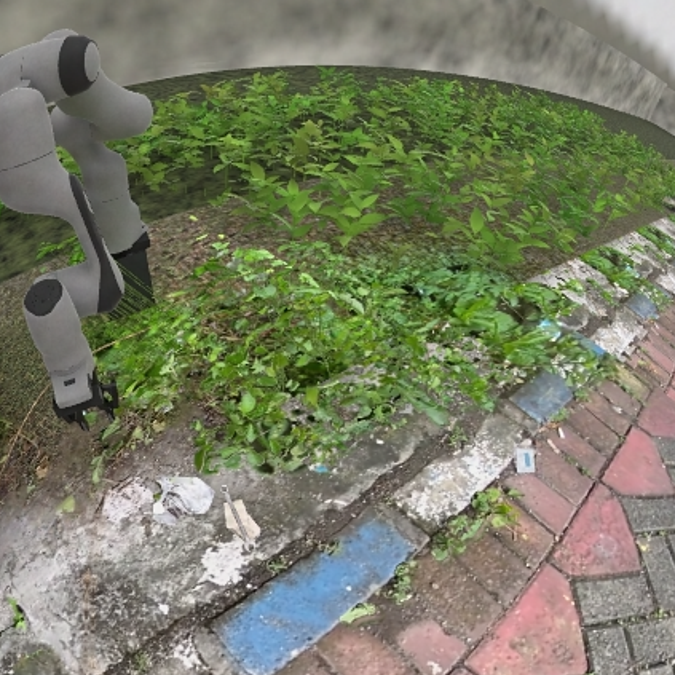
From where this photo was taken, how far away is the crumpled plastic bag @ [181, 501]? No need to be exact. Write numbers in words.
thirty-one inches
Guess how far point [99, 125] is from the lens. No need to be exact. Write numbers in words.
thirty inches
In this picture, how far from the camera is the weeds @ [158, 367]? No need to be exact. Write numbers in words.
thirty-seven inches
